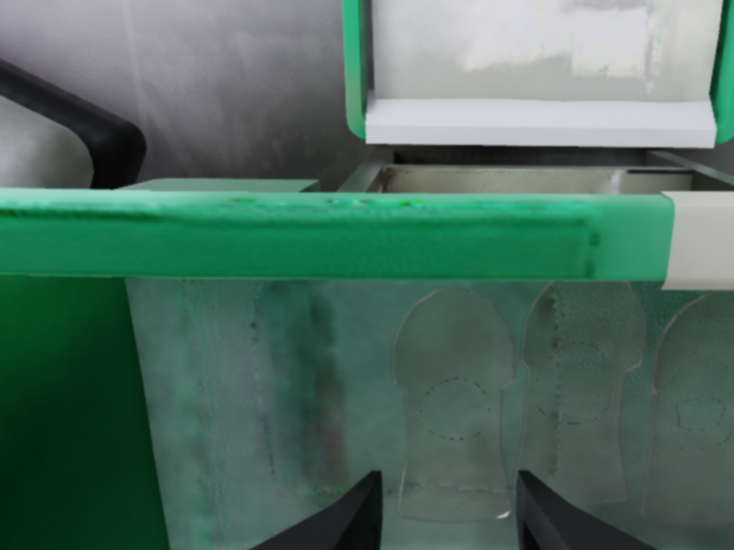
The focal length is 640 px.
1. What's the depth to the surface at (143, 371)? [cm] Tell me briefly.
From the lens, the surface at (143, 371) is about 20.0 centimeters away.
2. In order to align with the surface at (143, 371), should the arm translate left or right? Tell me briefly.
In the photo, the surface at (143, 371) is found to the left of the gripper.
